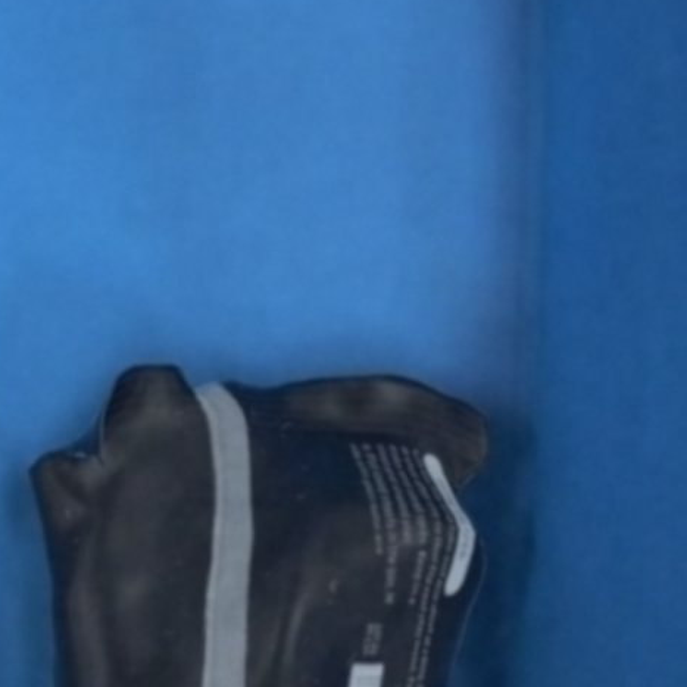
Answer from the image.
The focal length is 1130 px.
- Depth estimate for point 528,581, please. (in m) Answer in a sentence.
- In this image, the depth of point 528,581 is roughly 0.217 m.
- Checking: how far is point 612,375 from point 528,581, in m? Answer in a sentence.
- Point 612,375 and point 528,581 are 0.046 m apart.
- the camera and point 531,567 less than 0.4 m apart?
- yes
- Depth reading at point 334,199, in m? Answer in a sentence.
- From the viewpoint of this photo, point 334,199 is 0.216 m away.
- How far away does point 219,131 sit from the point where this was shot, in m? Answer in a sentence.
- The distance from the camera to point 219,131 is 0.213 m.
